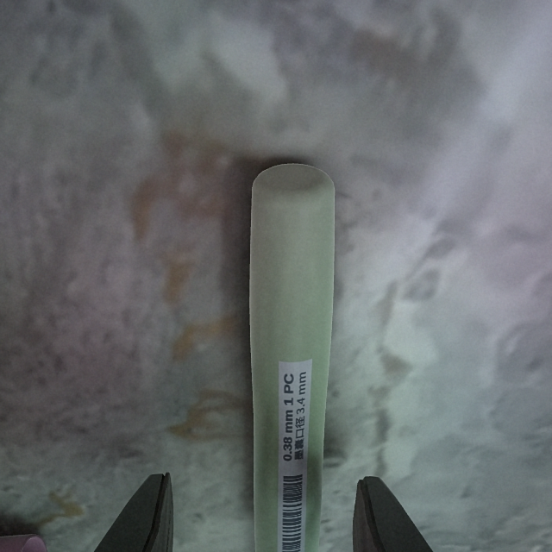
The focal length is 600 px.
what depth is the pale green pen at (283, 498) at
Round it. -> The camera is 10 cm from the pale green pen at (283, 498).
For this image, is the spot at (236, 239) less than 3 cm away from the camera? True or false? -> False.
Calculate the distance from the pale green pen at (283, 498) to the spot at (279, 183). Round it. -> Looks like 5 cm.
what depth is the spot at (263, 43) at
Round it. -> Depth: 7 cm.
